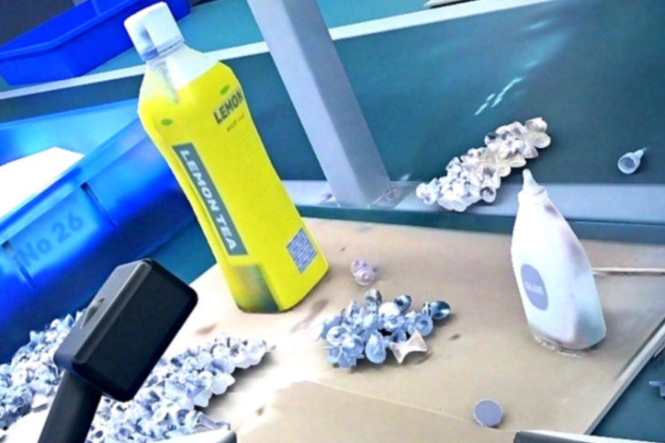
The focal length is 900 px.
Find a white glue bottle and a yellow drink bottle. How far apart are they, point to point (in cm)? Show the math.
White glue bottle: pixel (554, 294), depth ≈ 46.4 cm
Yellow drink bottle: pixel (244, 184), depth ≈ 62.7 cm
Gap across the image ≈ 18.0 cm
Depth gap = 62.7 - 46.4 = 16.3 cm
Distance = sqrt(gap across the image^2 + depth gap^2) = sqrt(18.0^2 + 16.3^2) = 24.3 cm
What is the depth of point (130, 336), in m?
0.275
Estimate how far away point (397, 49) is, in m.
1.172
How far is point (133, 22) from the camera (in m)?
0.591
